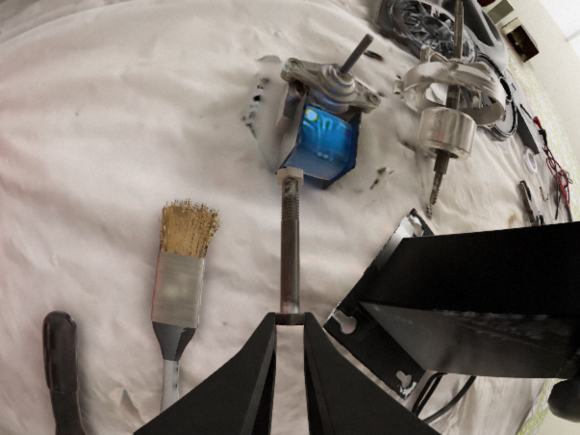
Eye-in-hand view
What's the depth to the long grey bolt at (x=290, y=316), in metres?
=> 0.094
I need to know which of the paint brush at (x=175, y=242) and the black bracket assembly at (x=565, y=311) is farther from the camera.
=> paint brush
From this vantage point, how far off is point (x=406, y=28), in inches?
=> 8.7
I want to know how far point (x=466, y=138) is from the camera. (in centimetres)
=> 15.5
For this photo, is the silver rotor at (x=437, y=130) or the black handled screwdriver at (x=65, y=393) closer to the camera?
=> black handled screwdriver
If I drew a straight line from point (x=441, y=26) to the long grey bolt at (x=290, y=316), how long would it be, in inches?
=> 14.0
